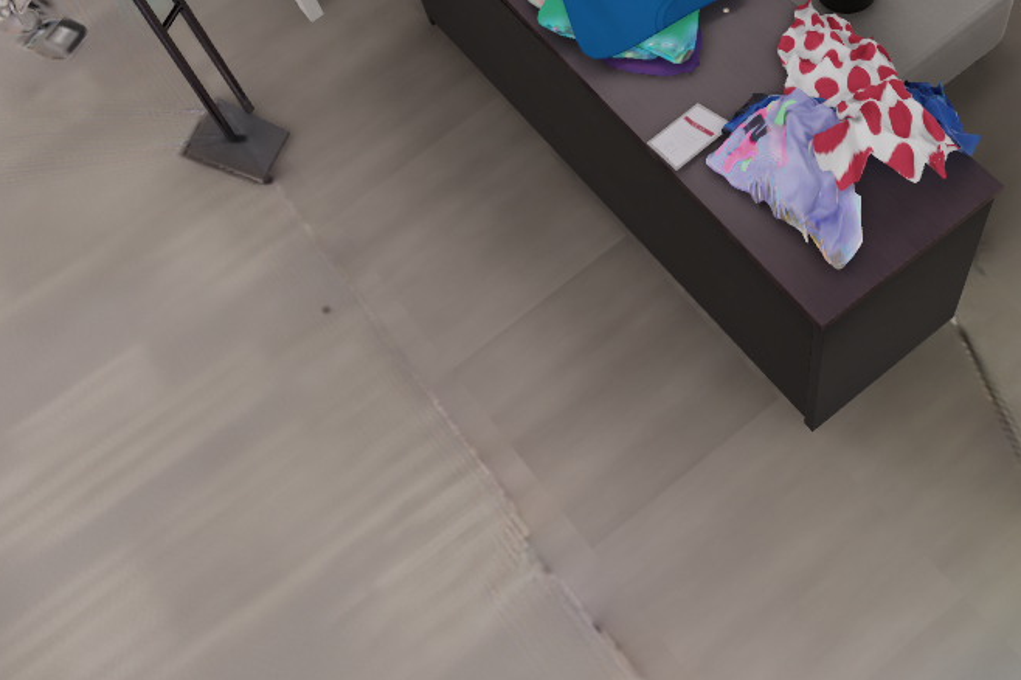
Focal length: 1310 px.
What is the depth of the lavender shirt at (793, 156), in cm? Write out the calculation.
True size ≈ 27.0 cm
Opposite edges: (745, 117), (861, 211)
Size in pixels = sqrt((861 - 745)^2 + (211 - 117)^2) = 149 px
Distance = focal length * true size / size in pixels = 1310 * 27.0 / 149 = 237.4 cm
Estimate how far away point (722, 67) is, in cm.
243.7
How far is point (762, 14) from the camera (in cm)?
247.3
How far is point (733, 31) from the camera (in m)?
2.469
